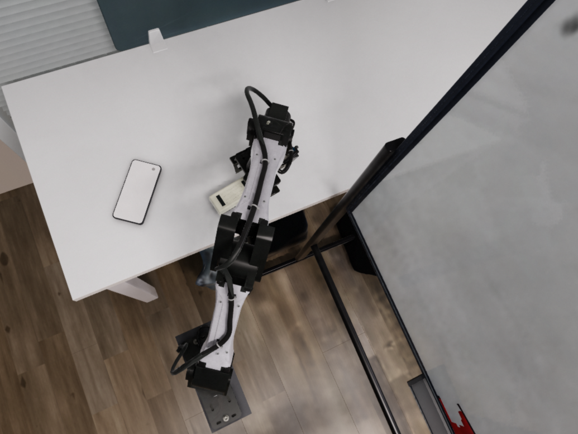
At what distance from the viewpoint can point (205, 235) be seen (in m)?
1.040

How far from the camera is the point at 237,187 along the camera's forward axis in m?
1.046

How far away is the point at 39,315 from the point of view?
5.360 feet

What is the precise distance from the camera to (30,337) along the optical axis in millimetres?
1607

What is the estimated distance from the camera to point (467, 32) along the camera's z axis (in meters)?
1.332

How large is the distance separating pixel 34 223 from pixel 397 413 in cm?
168.3

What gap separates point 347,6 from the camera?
51.12 inches

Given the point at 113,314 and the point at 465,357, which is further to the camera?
the point at 113,314

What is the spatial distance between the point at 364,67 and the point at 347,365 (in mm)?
1158

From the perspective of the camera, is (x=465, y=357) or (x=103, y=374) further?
(x=103, y=374)

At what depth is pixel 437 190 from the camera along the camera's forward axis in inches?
26.59

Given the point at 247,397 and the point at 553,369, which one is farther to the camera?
the point at 247,397

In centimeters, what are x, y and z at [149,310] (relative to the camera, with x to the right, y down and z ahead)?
(-56.4, 38.1, 169.5)

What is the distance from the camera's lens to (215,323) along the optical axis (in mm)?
767

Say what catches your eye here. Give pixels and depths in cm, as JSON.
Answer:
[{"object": "phone", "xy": [133, 185], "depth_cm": 104.0}]

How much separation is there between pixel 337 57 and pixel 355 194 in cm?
50.0

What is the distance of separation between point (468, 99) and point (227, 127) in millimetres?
711

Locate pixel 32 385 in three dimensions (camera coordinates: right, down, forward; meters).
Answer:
(-0.969, 0.634, 1.562)
